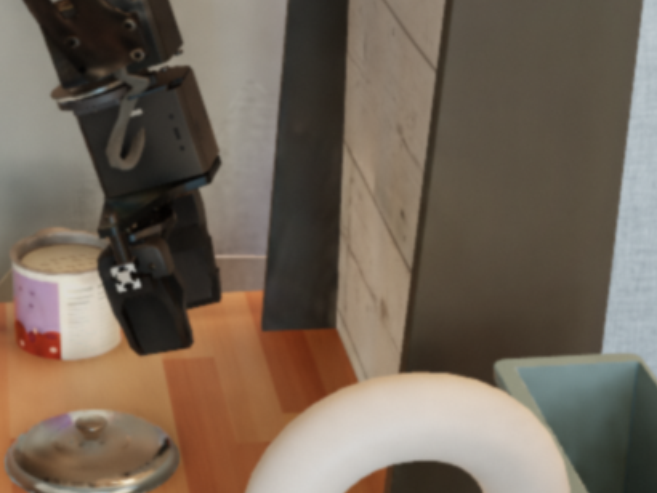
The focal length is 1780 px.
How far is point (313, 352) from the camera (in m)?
1.040
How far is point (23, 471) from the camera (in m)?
0.903
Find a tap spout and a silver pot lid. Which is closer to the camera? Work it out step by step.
Tap spout: at (433, 412), depth ≈ 52.0 cm
Silver pot lid: at (106, 450), depth ≈ 90.9 cm
Depths: 52.0 < 90.9
Answer: tap spout
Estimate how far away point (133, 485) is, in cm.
89.5
